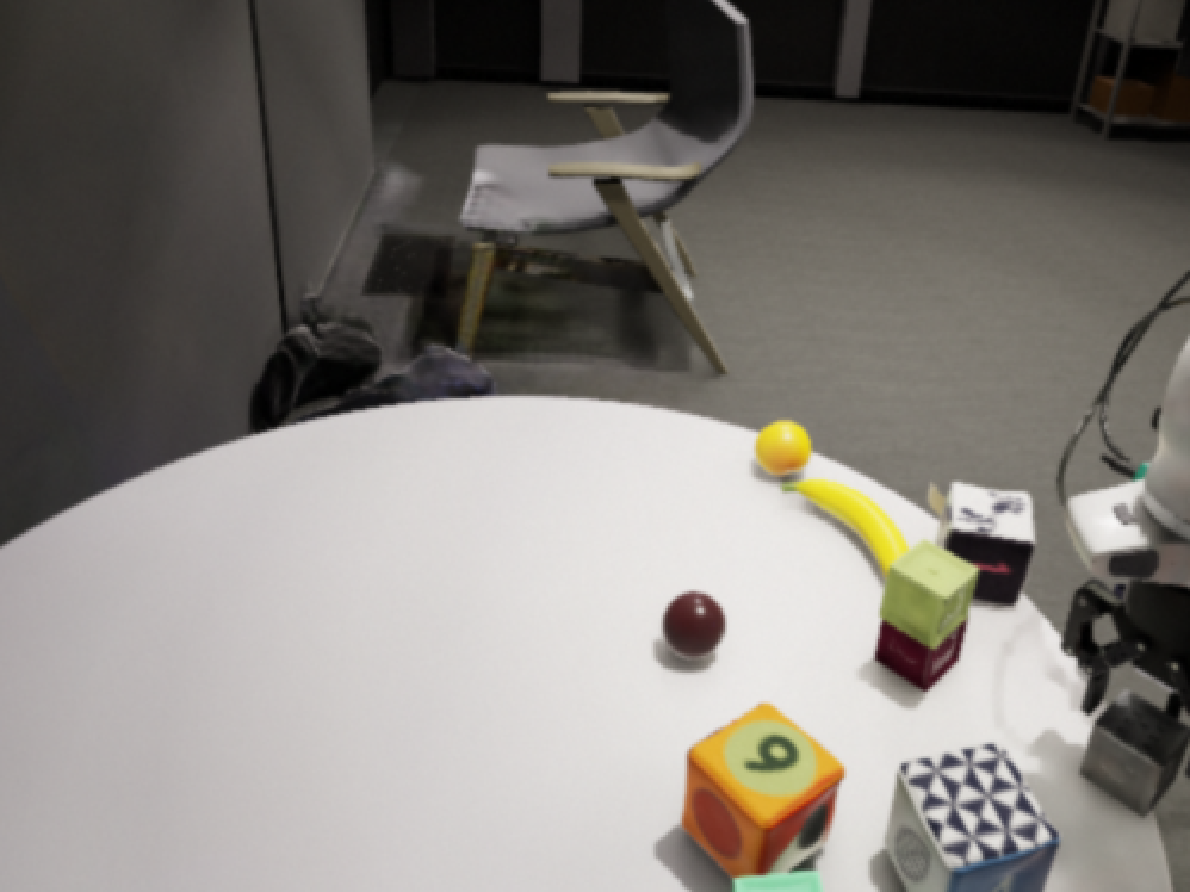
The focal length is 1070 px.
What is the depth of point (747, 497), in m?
1.116
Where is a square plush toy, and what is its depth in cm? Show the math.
Pixel: (943, 807)
Endpoints: (894, 862), (1046, 816)
Size in the image = sqrt((1046 - 894)^2 + (862 - 816)^2) = 159 px
Actual size ≈ 10.9 cm
Distance from the camera = focal length * actual size / size in the image = 1070 * 10.9 / 159 = 73.4 cm
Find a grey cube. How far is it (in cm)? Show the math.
Pixel: (1141, 771)
Endpoints: (1106, 793), (1161, 710)
Size in the image = sqrt((1161 - 1106)^2 + (793 - 710)^2) = 100 px
Actual size ≈ 7.5 cm
Distance from the camera = focal length * actual size / size in the image = 1070 * 7.5 / 100 = 80.2 cm
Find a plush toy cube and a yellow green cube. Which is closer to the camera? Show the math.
Plush toy cube: at (990, 542), depth ≈ 96.6 cm
Yellow green cube: at (924, 583), depth ≈ 85.1 cm
Compare the depths: 85.1 < 96.6
Closer to the camera: yellow green cube
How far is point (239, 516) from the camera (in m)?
1.014
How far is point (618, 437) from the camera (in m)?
1.198
